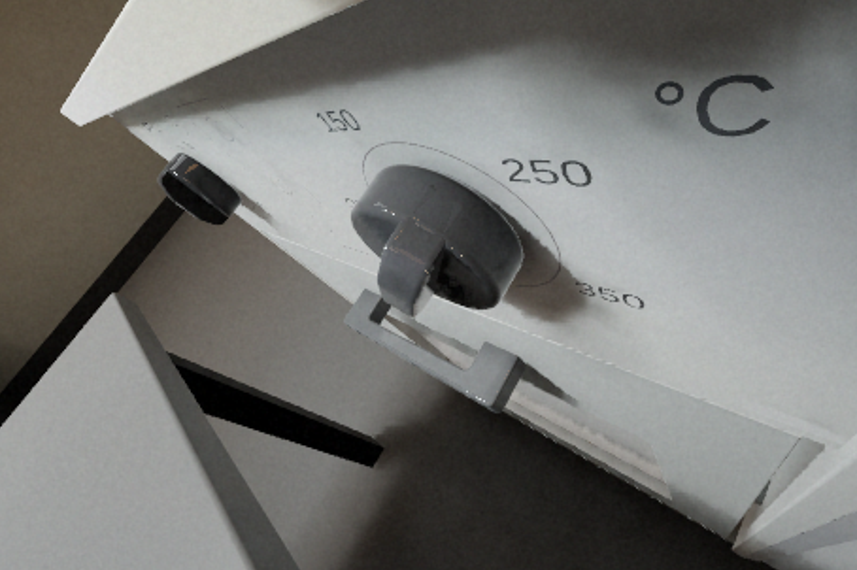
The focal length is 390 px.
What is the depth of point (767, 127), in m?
0.035
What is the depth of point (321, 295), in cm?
93.9
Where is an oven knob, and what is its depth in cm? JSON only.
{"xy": [408, 214], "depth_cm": 7.1}
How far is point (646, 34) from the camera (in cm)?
3.4
